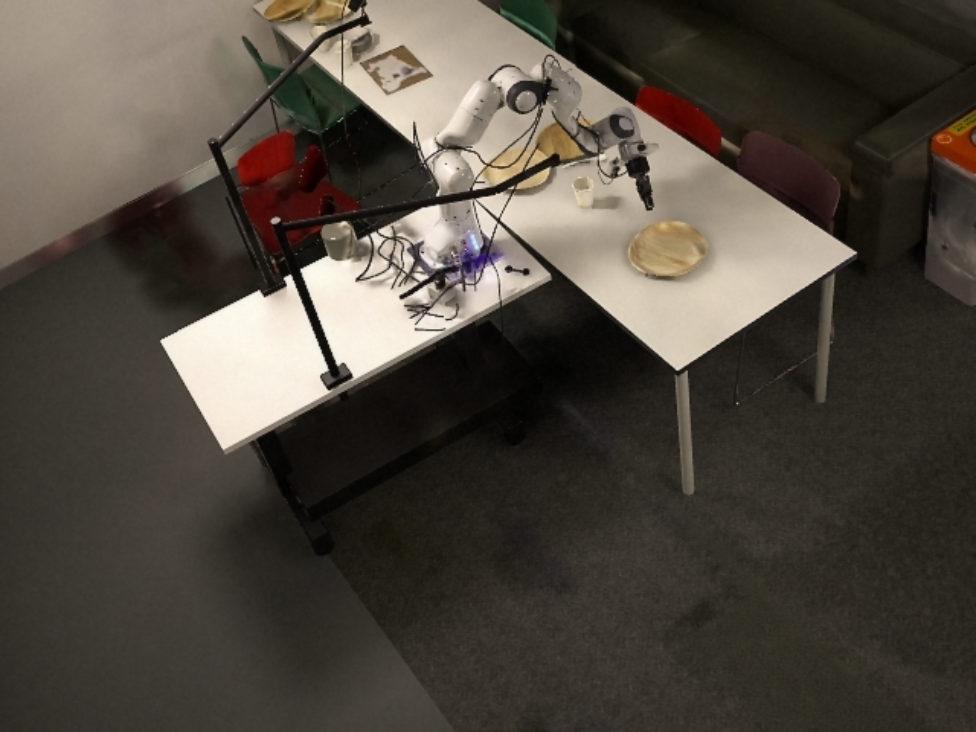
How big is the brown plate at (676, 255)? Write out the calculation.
Real span ≈ 26.4 cm
Edges: (628, 248), (709, 248)
Apparent span = 709 - 628 = 81 px
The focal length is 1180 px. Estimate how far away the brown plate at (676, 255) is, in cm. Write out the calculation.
Depth = focal length × real span / apparent span = 1180 × 26.4 / 81 = 384.6 cm
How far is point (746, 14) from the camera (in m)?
5.287
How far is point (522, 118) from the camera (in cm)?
454.6
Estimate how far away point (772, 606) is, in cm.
381.9
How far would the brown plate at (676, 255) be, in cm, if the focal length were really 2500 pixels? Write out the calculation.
Depth = focal length × real span / apparent span = 2500 × 26.4 / 81 = 814.8 cm
